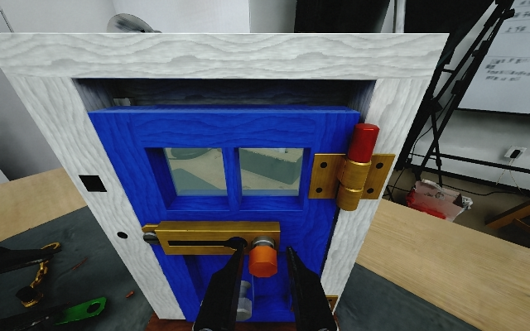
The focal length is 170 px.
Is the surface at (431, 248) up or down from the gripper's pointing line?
down

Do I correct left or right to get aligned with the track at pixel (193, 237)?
left

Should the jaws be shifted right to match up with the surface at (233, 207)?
no

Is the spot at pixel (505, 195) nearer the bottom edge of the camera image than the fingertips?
no

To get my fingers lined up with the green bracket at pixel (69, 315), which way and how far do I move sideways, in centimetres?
left: 27.1 centimetres

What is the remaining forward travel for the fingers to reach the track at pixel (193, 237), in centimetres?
0.6 centimetres

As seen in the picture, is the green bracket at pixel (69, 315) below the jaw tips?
yes

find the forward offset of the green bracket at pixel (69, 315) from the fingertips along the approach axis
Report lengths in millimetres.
76 millimetres

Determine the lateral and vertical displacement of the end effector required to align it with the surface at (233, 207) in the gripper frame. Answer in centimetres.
left: 2.4 centimetres; up: 2.8 centimetres

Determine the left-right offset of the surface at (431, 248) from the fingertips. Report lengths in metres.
right: 0.336 metres

